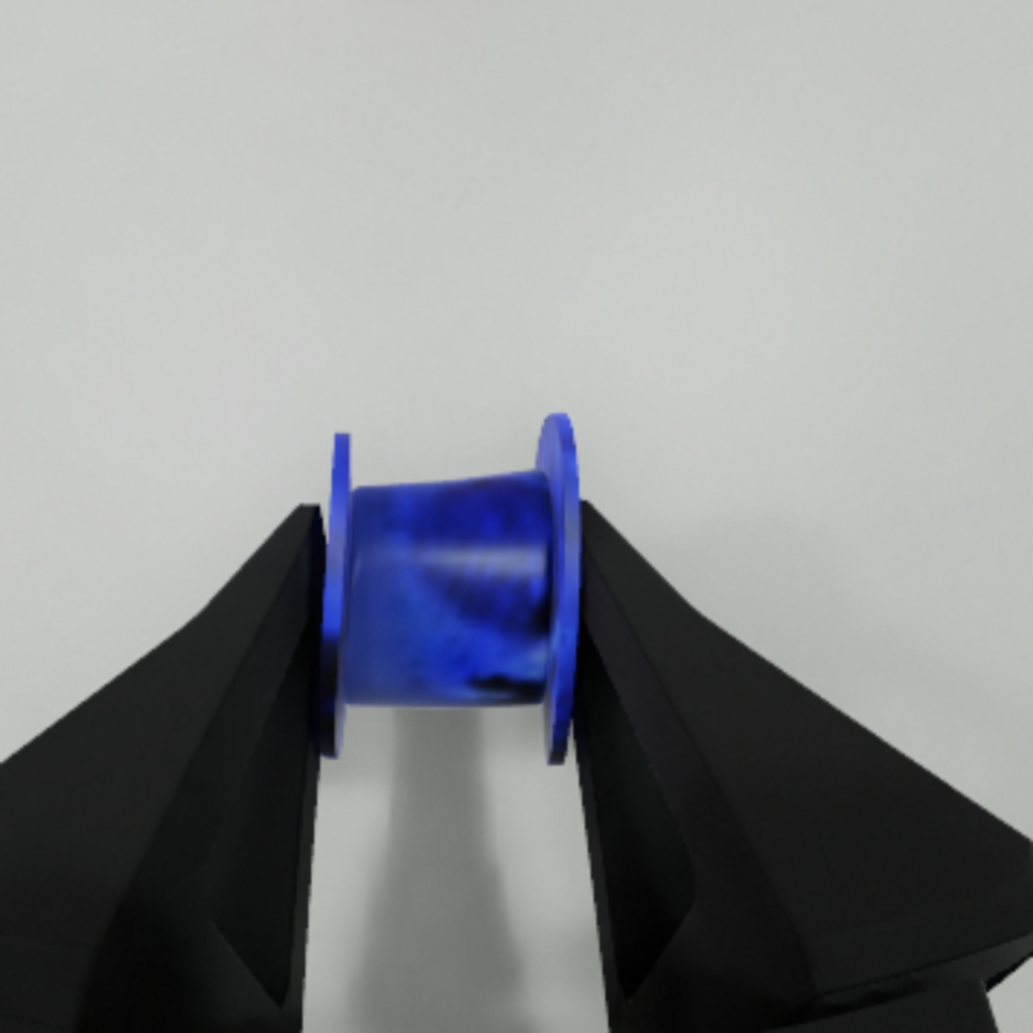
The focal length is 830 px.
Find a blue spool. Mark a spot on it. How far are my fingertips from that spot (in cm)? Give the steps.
Where the fingertips would meet: pixel (443, 536), depth ≈ 11.2 cm
Blue spool: pixel (481, 609), depth ≈ 9.5 cm
Forward = object depth − fingertip depth = 9.5 − 11.2 = -1.7 cm
Right of the fingertips ≈ 0.5 cm
Down from the fingertips ≈ 0.6 cm
Distance = √(forward² + right² + down²) = √((-1.7)² + 0.5² + 0.6²) = 1.9 cm
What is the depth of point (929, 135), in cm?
18.1
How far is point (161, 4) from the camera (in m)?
0.19
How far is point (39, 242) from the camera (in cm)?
16.9
